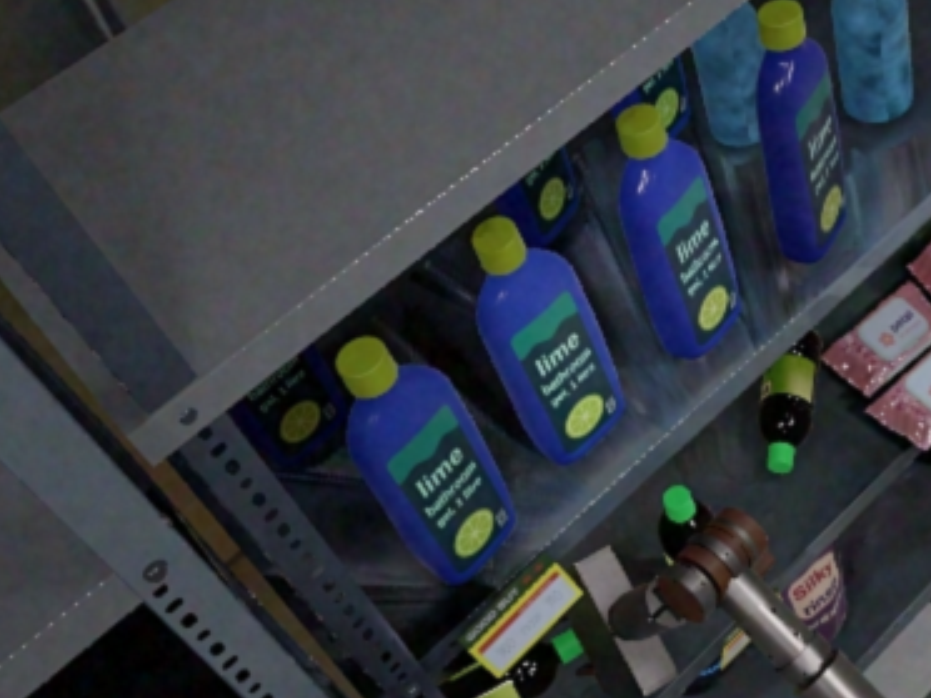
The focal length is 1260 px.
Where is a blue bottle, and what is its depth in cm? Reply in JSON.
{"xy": [536, 346], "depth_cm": 99.7}
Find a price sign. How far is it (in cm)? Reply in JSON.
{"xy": [551, 596], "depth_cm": 108.3}
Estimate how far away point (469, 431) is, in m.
0.98
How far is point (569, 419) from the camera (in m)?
1.07
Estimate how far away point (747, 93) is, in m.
1.27
